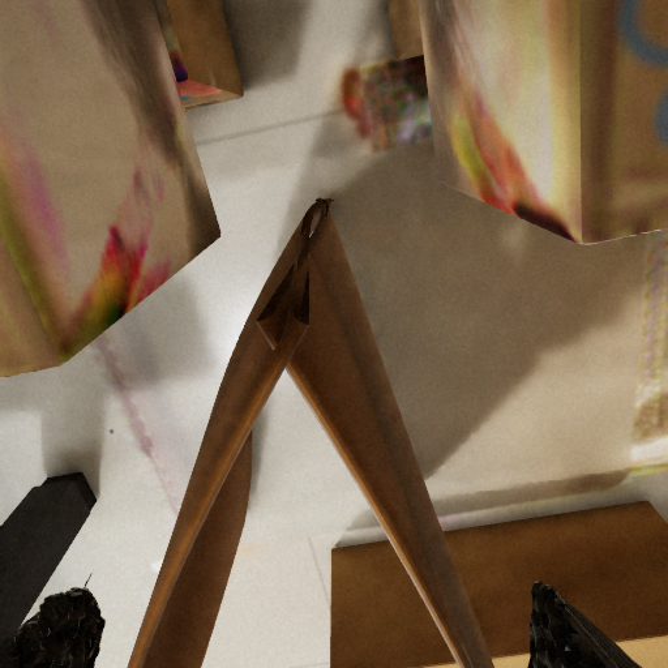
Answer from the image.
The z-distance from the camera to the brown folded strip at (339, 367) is 14 centimetres.
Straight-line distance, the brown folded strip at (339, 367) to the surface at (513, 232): 30 centimetres.
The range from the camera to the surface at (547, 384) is 45 centimetres.
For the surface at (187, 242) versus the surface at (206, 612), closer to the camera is the surface at (187, 242).
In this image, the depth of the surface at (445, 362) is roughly 44 centimetres.
